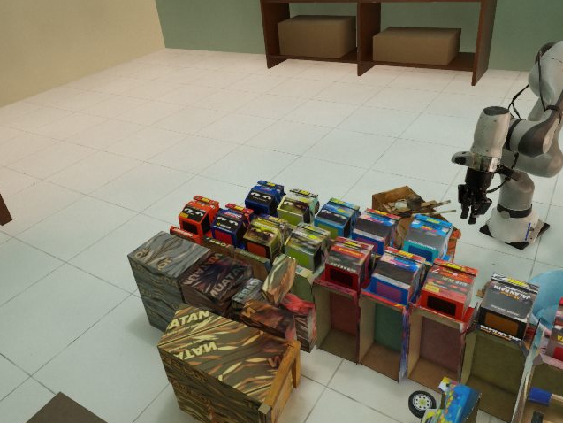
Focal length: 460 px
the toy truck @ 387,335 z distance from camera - 1.36 meters
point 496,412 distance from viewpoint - 1.19 meters
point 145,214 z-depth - 2.16 meters
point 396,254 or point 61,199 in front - point 396,254
